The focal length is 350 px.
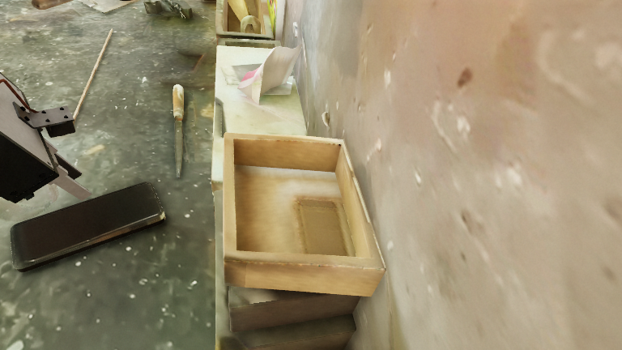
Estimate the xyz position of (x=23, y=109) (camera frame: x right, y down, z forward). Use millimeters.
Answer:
(-286, -65, 349)

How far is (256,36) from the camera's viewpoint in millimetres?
670

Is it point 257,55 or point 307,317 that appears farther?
point 257,55

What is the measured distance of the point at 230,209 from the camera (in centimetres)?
24.5

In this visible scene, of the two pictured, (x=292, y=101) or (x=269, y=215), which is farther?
(x=292, y=101)

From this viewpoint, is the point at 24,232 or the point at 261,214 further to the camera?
the point at 24,232

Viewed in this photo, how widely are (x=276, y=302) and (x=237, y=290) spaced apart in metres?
0.029

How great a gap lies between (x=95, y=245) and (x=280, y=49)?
13.66 inches

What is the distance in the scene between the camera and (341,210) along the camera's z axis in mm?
299

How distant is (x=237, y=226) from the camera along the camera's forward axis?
27.5 centimetres

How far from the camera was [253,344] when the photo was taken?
0.876ft

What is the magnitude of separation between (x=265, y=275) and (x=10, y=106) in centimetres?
30.3

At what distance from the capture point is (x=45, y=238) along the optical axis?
43.9 centimetres

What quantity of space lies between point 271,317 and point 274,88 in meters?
0.343

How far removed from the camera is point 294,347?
284mm

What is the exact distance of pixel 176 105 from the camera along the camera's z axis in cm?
63.6

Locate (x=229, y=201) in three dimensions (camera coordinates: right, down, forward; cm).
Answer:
(-5.8, 1.9, 24.9)
